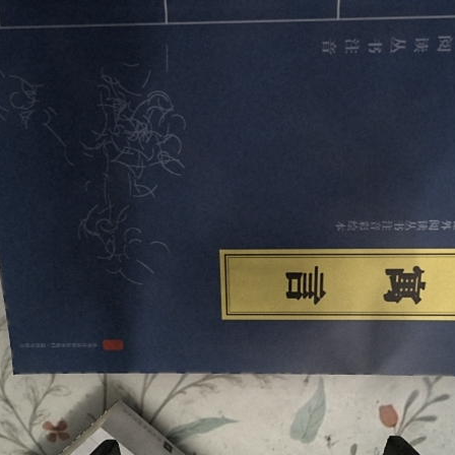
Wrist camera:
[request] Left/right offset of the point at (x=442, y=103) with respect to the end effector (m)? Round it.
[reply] I'd say 0.06 m to the right.
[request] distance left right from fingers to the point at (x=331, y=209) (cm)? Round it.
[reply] Close to 3 cm to the right.
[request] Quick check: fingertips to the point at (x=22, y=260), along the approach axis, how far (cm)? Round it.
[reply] Close to 3 cm.
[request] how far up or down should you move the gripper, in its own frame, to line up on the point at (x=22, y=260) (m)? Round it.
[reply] Go 0.05 m up.
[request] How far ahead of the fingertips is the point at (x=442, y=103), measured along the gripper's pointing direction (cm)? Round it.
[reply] 4 cm forward.
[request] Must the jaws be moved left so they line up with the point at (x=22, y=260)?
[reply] yes
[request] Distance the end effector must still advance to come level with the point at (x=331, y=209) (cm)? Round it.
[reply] 4 cm more.
